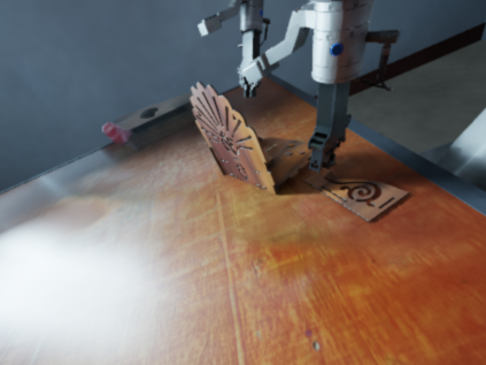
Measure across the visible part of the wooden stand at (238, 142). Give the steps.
Actual size: about 24.8 cm
Edges: (194, 116), (295, 176)
Apparent size = sqrt((295 - 194)^2 + (176 - 116)^2) = 117 px
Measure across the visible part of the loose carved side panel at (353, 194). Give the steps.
Actual size: about 16.1 cm
Edges: (304, 178), (389, 207)
Apparent size = sqrt((389 - 304)^2 + (207 - 178)^2) = 90 px
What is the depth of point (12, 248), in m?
0.691
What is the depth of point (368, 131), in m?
0.493
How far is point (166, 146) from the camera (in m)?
0.885
